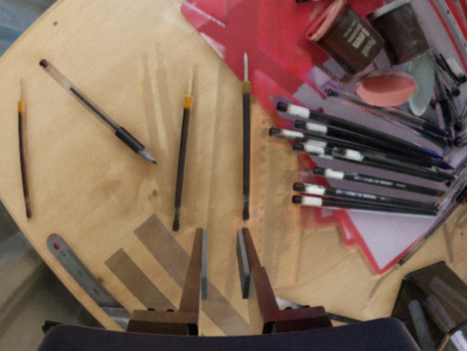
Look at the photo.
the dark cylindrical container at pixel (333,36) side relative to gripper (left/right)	right
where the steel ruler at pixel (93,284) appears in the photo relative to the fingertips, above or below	below
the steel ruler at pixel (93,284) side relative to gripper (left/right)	left
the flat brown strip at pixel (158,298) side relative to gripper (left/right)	left
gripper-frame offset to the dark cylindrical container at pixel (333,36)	right by 2.9 inches, up by 5.4 inches and forward by 0.7 inches
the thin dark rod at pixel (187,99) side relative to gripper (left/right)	left
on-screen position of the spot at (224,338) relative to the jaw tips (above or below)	below
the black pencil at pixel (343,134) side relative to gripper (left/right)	right
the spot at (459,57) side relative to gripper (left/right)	right
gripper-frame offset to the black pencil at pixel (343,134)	right by 3.6 inches, up by 2.6 inches and forward by 1.3 inches
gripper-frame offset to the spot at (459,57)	right by 9.0 inches, up by 5.9 inches and forward by 1.8 inches
